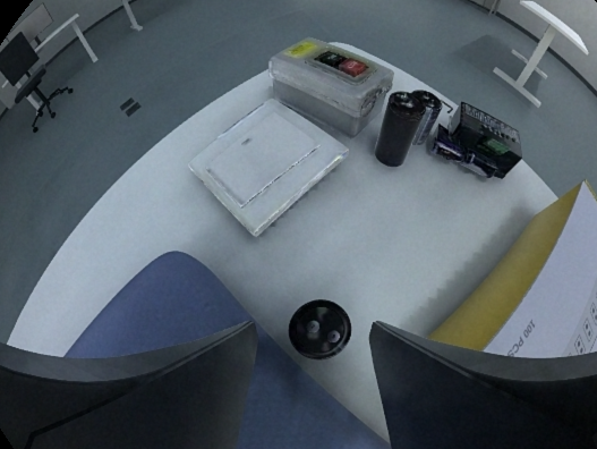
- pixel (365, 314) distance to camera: 6.1 inches.
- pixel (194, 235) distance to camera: 7.3 inches.
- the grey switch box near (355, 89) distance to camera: 6.7 inches.
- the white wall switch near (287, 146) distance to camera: 7.1 inches.
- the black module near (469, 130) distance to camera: 6.8 inches.
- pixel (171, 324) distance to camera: 4.8 inches.
